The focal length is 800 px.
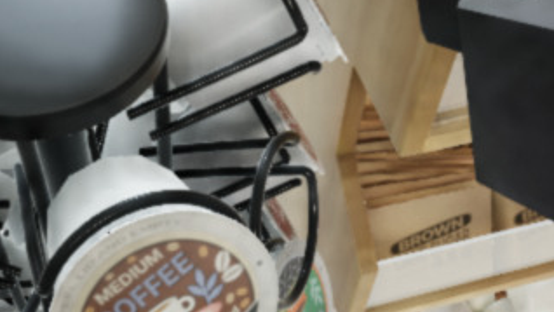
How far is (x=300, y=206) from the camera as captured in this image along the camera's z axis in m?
0.402

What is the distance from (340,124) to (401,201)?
67 millimetres

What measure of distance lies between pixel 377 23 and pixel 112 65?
105mm

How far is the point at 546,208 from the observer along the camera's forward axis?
102mm

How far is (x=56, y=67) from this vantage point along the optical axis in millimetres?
181

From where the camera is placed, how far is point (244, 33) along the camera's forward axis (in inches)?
8.60

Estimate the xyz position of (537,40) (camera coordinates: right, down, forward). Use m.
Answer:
(0.029, -0.013, 0.092)

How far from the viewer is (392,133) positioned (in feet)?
0.870

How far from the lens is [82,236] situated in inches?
6.26

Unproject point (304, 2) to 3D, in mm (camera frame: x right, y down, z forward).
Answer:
(7, -41, 214)

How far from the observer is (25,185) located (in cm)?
19.6

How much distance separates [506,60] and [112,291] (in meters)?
0.094

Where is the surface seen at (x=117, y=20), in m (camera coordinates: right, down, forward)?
(-0.038, -0.033, 0.191)

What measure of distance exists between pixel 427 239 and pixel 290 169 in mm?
147

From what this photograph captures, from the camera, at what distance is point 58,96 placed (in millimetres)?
176

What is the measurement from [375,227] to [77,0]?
204mm

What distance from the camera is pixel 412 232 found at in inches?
14.44

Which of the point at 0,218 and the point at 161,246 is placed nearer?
the point at 161,246

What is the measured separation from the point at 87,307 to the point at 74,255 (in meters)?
0.012
